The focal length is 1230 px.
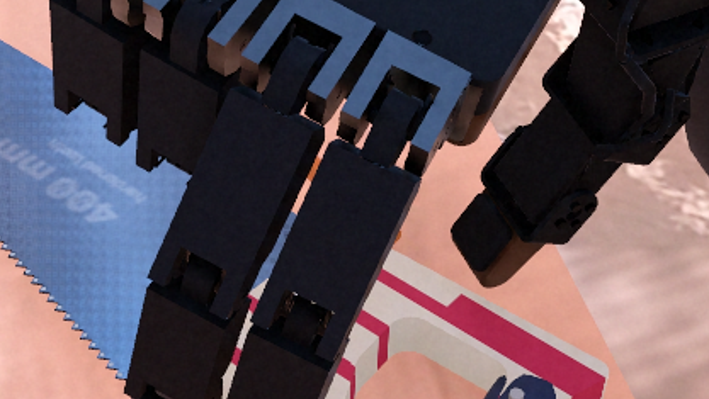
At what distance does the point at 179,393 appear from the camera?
362mm

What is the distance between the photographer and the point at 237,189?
325 millimetres

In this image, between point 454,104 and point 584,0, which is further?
point 584,0

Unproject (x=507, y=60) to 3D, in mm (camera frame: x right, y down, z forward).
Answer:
(41, -37, 327)

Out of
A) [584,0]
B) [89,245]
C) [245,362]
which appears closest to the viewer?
[245,362]

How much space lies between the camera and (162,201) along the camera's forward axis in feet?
1.669

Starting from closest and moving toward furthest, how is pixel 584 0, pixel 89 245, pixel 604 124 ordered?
pixel 584 0 → pixel 604 124 → pixel 89 245

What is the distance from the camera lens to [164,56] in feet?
1.097

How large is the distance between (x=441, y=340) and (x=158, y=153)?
0.440 ft

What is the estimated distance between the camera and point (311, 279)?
0.322 meters

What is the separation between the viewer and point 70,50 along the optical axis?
0.351m

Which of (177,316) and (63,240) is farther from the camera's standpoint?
(63,240)

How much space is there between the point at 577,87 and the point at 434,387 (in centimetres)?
12.1

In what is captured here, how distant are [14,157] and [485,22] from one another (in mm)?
269

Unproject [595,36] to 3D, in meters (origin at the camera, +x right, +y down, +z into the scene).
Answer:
(0.078, -0.052, 0.396)

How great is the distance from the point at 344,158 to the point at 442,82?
32mm

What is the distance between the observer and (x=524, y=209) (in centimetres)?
42.7

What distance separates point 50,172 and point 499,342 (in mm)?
208

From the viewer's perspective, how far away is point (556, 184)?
417 millimetres

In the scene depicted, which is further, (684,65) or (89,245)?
(89,245)

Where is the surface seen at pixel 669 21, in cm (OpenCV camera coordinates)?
(9.8, -5.5, 38.2)

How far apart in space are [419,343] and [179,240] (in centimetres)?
15.2

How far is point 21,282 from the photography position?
1.597 ft
